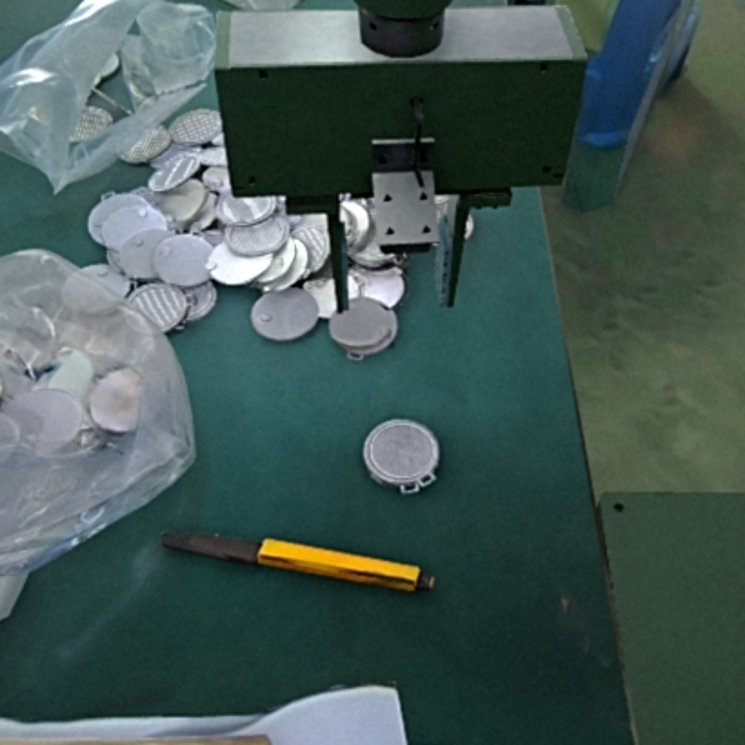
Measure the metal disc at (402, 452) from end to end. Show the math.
Real size ≈ 4.2 cm
Endpoints: (363, 450), (439, 454)
Size in the image = sqrt((439 - 363)^2 + (454 - 450)^2) = 76 px
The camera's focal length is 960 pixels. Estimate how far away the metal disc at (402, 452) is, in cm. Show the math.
Distance = focal length * real size / size in the image = 960 * 4.2 / 76 = 53.1 cm
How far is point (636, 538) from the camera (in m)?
1.06
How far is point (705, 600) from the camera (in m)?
1.02
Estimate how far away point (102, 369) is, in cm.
55.5
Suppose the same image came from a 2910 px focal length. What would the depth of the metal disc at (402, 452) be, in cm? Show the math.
Distance = focal length * real size / size in the image = 2910 * 4.2 / 76 = 160.8 cm
